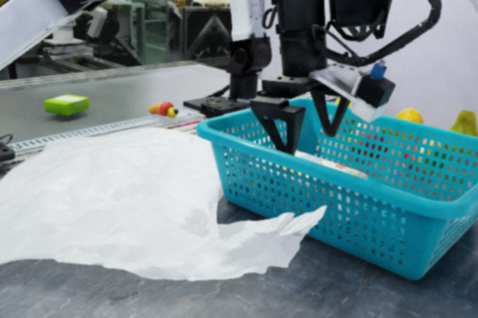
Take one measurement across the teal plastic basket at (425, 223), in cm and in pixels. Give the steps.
Real size ≈ 33.0 cm
Edge pixels: (212, 153), (477, 216)
Size in the image = √((477 − 212)² + (216 − 153)²) = 272 px
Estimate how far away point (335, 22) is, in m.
0.612
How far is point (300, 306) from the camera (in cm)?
47.2
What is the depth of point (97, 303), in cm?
45.7
